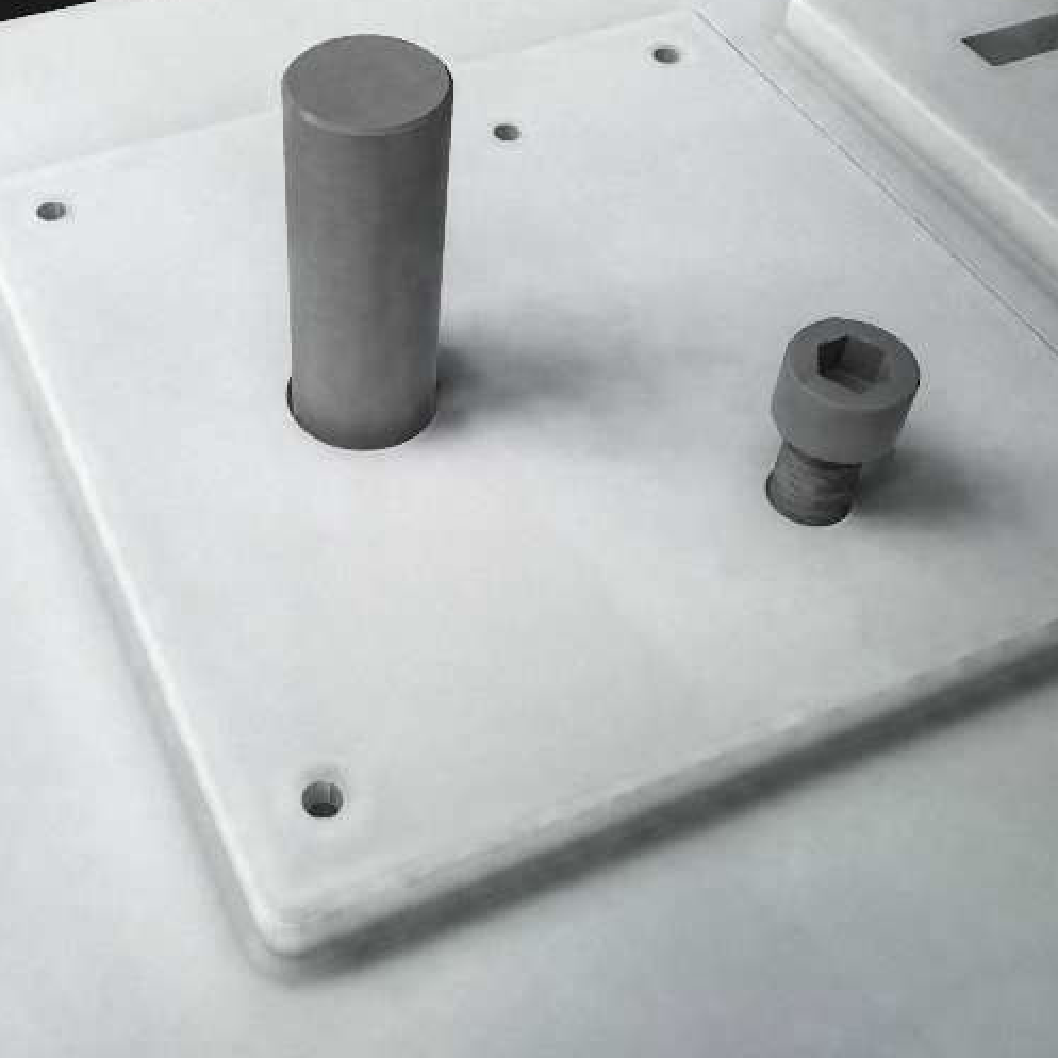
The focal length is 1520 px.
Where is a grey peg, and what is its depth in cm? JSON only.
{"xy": [362, 167], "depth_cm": 13.8}
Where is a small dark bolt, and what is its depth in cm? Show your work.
Location: (839, 418)
Edge pixels: (791, 519), (870, 323)
Apparent span = √((870 − 791)² + (519 − 323)²) = 211 px
Real span ≈ 2.2 cm
Depth = focal length × real span ÷ apparent span = 1520 × 2.2 ÷ 211 = 15.8 cm
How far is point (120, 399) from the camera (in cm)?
17.1
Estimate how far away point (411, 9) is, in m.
0.239
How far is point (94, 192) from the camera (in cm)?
19.5
